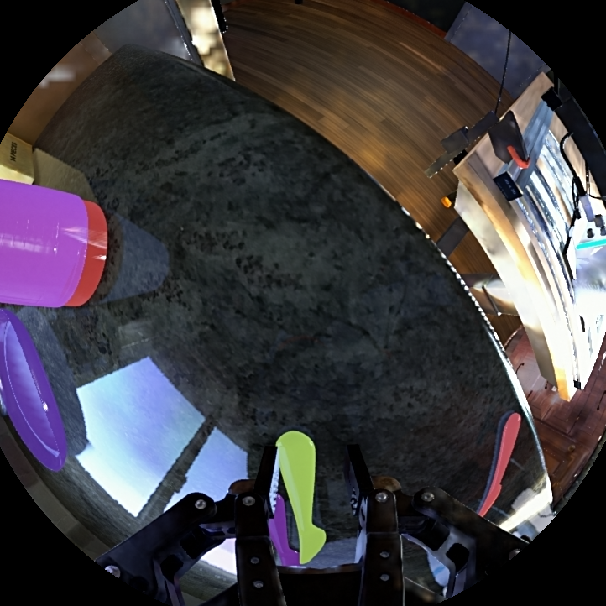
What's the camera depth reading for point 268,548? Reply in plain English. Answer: 1.6 inches or so.
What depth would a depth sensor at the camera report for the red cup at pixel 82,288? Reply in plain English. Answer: Estimated at 3.8 inches.
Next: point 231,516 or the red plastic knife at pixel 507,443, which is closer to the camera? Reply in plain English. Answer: I'd say point 231,516.
